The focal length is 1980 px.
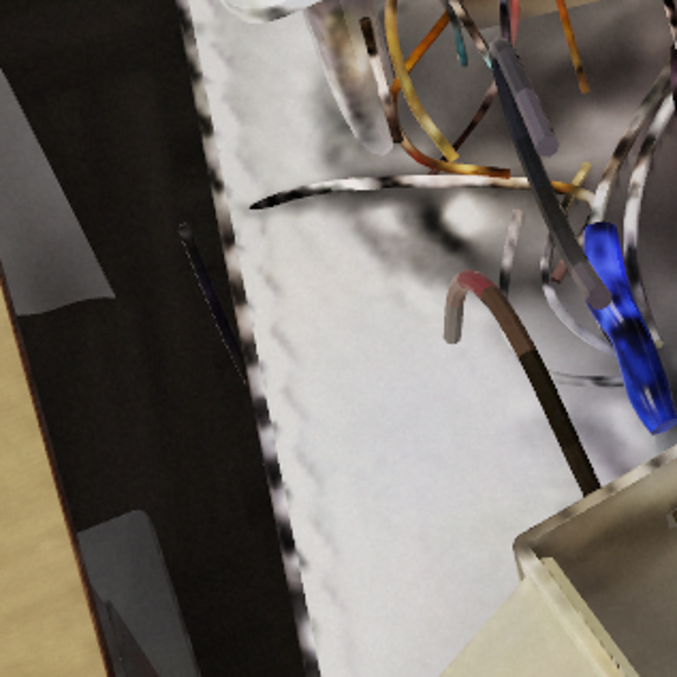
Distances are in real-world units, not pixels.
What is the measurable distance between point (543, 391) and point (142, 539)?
1.214 m

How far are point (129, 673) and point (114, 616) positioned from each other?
0.049 meters

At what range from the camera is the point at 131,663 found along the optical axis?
58.44 inches

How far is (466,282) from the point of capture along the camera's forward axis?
74.5cm

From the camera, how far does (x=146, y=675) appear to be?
1.542 metres

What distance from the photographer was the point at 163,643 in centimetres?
181.3

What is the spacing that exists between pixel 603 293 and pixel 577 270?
28 millimetres

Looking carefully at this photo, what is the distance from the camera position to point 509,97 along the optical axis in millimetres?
676

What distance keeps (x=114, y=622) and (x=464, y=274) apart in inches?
31.67

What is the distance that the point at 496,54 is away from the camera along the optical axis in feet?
2.098

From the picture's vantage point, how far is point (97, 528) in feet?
6.191

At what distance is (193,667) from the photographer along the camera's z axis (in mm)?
1795

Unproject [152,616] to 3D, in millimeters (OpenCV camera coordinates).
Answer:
(-167, 250, 1829)

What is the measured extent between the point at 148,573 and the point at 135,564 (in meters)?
0.016

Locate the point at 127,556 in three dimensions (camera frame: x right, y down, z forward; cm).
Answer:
(-19.4, 20.0, 186.6)

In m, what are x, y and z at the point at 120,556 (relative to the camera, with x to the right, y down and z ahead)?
(-0.200, 0.200, 1.867)

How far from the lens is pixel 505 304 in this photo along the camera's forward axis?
2.341ft
